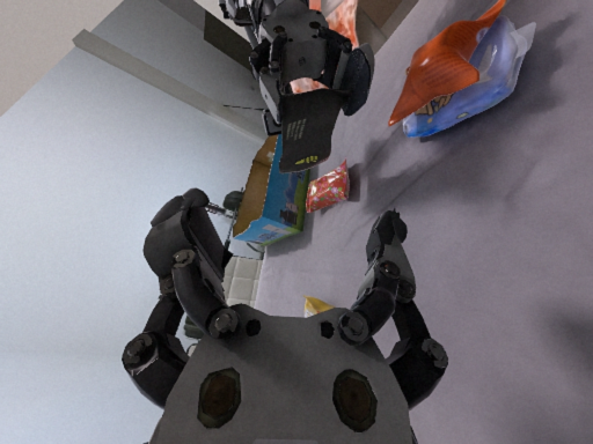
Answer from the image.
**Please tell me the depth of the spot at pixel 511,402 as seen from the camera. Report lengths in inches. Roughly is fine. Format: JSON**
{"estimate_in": 5}

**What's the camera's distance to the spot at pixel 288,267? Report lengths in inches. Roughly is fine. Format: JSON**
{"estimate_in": 18}

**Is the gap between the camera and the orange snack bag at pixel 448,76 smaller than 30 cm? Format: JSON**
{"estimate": true}

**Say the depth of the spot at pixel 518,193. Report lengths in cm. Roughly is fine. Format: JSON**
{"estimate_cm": 15}

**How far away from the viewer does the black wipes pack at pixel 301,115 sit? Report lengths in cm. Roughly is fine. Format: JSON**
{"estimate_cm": 20}

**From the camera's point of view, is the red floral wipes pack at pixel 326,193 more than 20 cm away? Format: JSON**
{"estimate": true}

